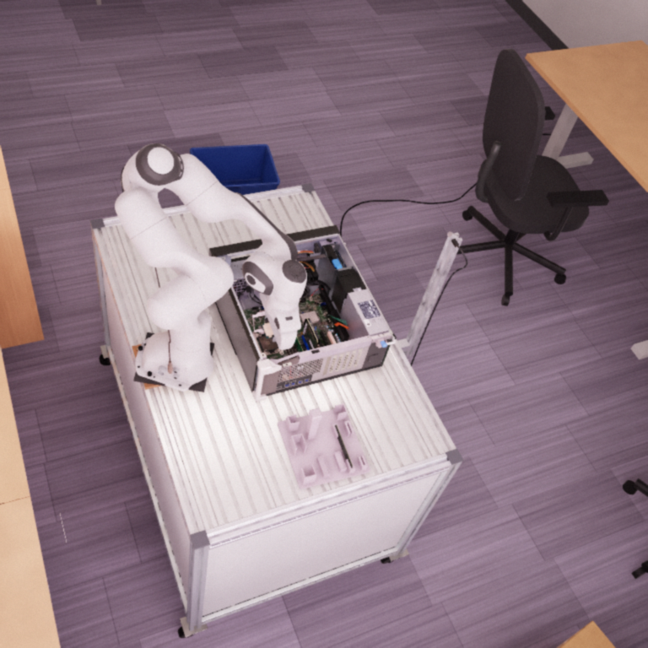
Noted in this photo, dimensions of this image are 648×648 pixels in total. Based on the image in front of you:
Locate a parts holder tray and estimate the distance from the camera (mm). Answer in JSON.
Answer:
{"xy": [305, 450], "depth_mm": 2129}

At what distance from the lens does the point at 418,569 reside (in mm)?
2836

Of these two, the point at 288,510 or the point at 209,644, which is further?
the point at 209,644

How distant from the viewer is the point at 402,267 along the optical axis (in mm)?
3794

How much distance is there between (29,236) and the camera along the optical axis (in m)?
3.56

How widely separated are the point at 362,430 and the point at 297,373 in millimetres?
252

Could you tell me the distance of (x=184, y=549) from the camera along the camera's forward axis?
228.7 cm

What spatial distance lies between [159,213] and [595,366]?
2411mm

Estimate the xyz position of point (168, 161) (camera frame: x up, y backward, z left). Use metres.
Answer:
(0.399, -1.876, 0.382)

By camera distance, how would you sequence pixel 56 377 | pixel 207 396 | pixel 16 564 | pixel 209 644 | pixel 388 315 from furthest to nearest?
pixel 388 315
pixel 56 377
pixel 209 644
pixel 207 396
pixel 16 564

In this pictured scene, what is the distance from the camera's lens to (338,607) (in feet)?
8.88

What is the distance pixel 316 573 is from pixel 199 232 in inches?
48.45

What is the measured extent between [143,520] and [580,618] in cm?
164.5

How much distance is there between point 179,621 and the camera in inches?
102.26

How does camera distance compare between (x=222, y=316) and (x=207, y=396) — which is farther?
(x=222, y=316)

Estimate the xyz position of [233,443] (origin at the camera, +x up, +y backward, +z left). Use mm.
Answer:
(-333, -2132, 253)

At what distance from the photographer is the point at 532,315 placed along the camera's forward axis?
372.0 cm

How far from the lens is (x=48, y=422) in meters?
2.98
